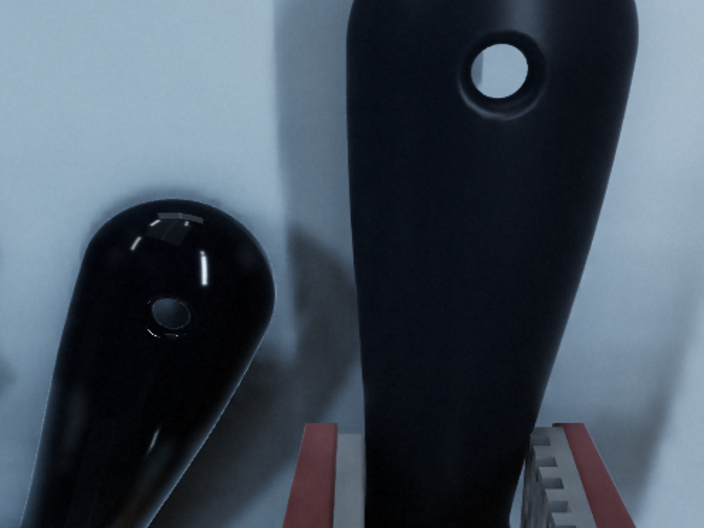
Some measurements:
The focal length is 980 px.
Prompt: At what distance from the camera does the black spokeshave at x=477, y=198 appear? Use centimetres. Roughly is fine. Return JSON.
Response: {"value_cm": 9}

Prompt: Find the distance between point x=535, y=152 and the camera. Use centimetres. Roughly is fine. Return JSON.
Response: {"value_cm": 9}

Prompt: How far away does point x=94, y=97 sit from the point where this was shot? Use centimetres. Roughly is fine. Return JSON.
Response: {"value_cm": 13}

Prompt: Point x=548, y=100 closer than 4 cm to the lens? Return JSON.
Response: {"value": false}

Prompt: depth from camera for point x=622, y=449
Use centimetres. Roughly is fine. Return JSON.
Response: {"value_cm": 16}

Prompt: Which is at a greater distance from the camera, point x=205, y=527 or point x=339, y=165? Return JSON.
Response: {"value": "point x=205, y=527"}

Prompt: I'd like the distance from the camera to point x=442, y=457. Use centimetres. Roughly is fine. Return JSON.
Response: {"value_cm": 11}

